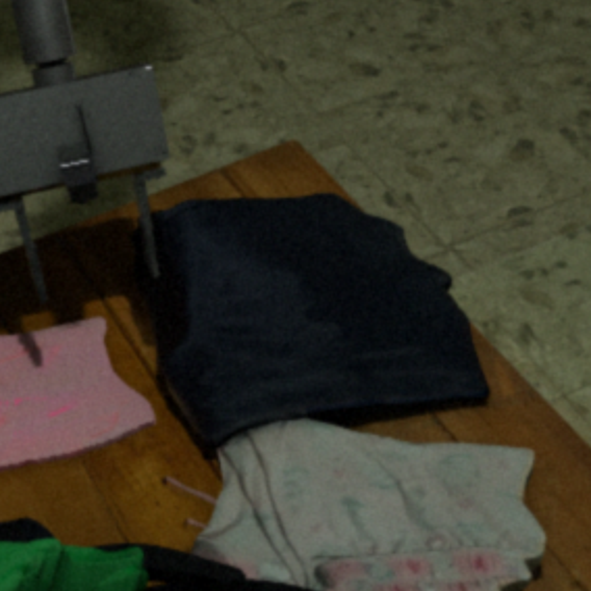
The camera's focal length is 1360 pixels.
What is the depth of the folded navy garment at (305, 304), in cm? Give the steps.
Real size ≈ 28.9 cm
Edges: (152, 333), (451, 277)
Size in the image = sqrt((451 - 152)^2 + (333 - 277)^2) = 304 px
Distance from the camera = focal length * real size / size in the image = 1360 * 28.9 / 304 = 129.3 cm
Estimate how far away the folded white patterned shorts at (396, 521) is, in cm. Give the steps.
Real size ≈ 29.0 cm
Edges: (193, 494), (544, 541)
Size in the image = sqrt((544 - 193)^2 + (541 - 494)^2) = 354 px
Distance from the camera = focal length * real size / size in the image = 1360 * 29.0 / 354 = 111.4 cm
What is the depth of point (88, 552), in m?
0.721
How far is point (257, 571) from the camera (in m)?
1.083
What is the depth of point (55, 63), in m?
1.159
